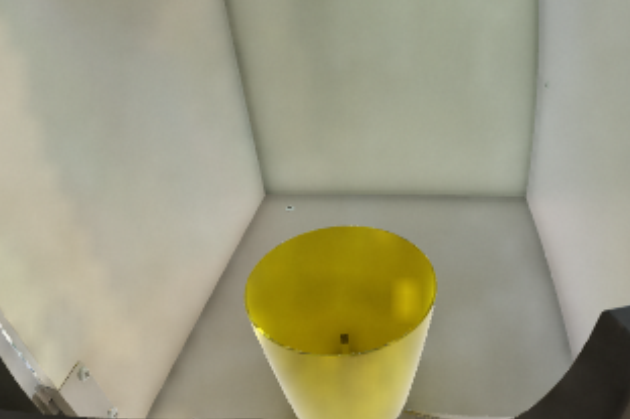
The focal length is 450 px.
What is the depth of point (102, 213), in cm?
20.2
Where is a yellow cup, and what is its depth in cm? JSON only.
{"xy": [343, 294], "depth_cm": 22.5}
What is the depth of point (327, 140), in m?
0.368
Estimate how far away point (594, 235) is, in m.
0.189
